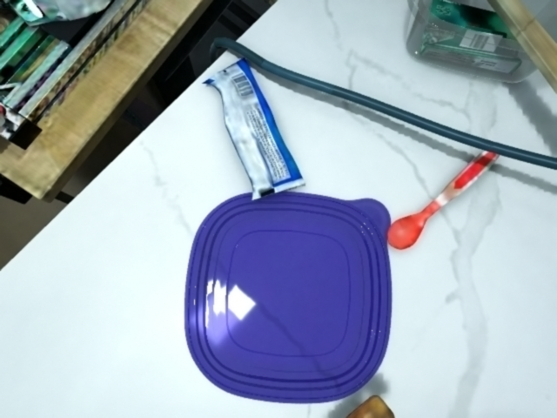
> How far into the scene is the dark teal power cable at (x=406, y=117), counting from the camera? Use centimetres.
Around 32.3cm.
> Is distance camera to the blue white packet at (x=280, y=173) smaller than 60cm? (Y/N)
Y
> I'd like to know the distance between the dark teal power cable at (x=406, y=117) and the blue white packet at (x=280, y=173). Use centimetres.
About 11.6cm apart.
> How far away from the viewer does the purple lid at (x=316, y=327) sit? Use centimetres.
Roughly 32.4cm.
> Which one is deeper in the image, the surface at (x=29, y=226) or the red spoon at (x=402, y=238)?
The surface at (x=29, y=226) lies farther out.
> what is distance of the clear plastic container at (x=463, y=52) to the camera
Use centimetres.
About 34.8cm from the camera.
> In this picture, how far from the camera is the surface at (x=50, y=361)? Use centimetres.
About 31.9cm from the camera.
